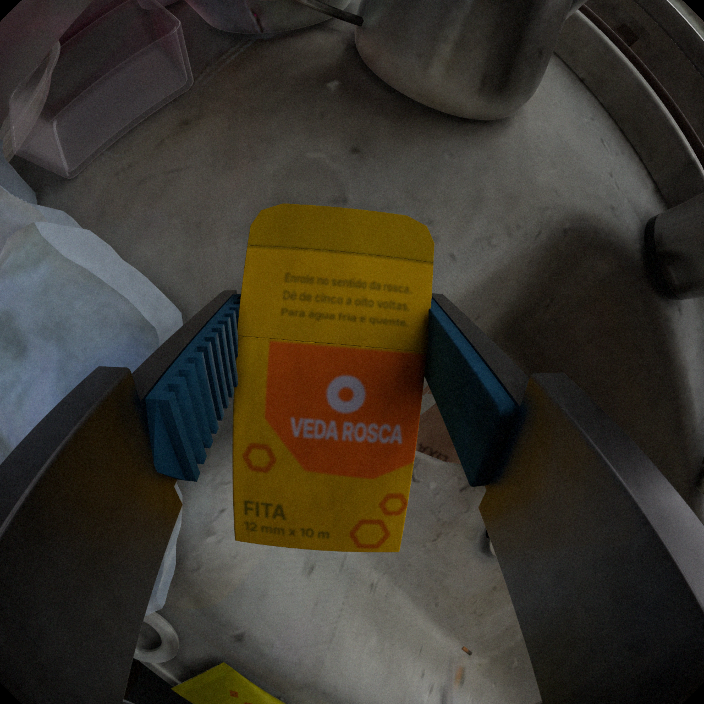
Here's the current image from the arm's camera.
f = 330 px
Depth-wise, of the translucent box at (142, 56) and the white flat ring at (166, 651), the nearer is the translucent box.
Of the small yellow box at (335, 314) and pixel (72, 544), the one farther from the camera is the small yellow box at (335, 314).
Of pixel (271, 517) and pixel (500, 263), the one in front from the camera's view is pixel (271, 517).
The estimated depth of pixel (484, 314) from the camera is 0.21m.
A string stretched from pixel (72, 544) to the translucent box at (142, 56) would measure 0.18m.
